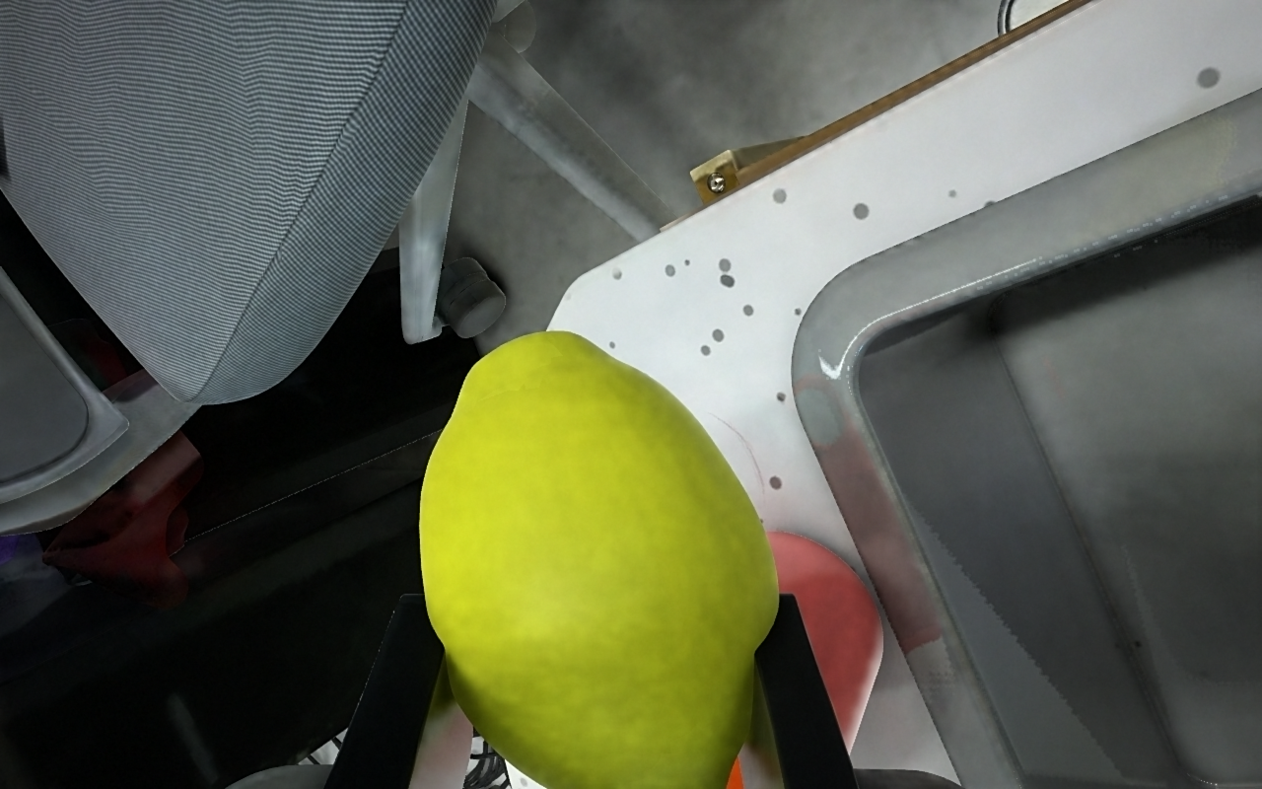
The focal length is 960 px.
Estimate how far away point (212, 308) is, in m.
0.488
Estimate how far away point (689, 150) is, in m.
0.841
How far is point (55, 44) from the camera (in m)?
0.500
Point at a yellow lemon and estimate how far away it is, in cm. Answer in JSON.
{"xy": [576, 559], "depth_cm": 9.3}
